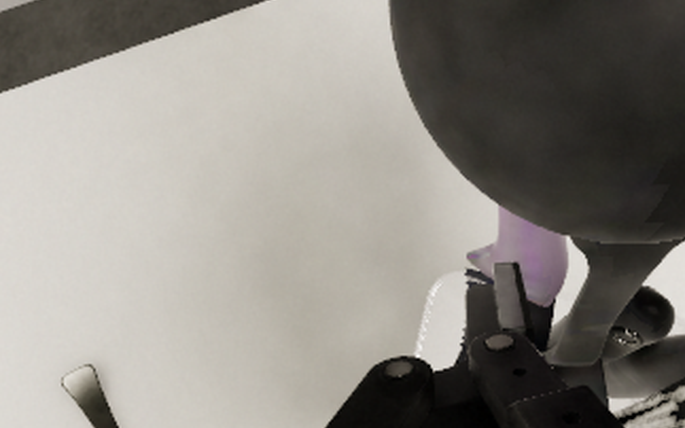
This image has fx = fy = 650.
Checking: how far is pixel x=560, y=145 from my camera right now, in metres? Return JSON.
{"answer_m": 0.096}

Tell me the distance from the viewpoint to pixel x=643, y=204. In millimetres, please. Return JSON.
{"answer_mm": 100}

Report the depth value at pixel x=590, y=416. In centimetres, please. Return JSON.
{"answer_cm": 8.5}

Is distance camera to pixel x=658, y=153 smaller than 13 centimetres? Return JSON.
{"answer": true}

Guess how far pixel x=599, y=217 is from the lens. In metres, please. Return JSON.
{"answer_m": 0.106}

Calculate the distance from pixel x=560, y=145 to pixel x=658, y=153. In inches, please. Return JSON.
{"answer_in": 0.6}

